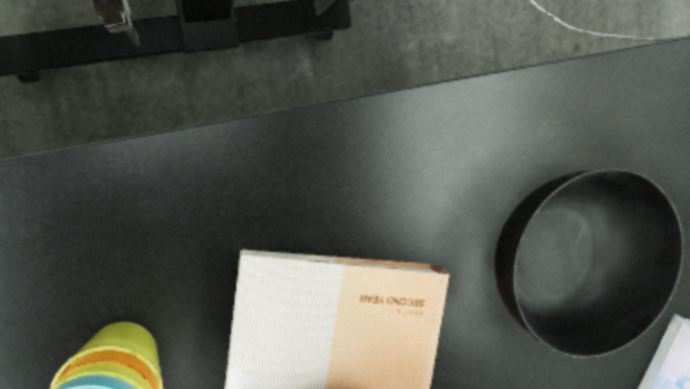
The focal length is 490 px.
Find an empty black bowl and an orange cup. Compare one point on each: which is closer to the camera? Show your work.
Empty black bowl: pixel (553, 261), depth ≈ 49.0 cm
Orange cup: pixel (115, 359), depth ≈ 33.3 cm
Depths: 33.3 < 49.0
Closer: orange cup
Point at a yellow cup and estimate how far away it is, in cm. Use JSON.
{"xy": [89, 369], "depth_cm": 31.2}
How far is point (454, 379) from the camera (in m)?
0.50
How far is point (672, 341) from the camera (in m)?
0.53
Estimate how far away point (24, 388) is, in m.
0.42
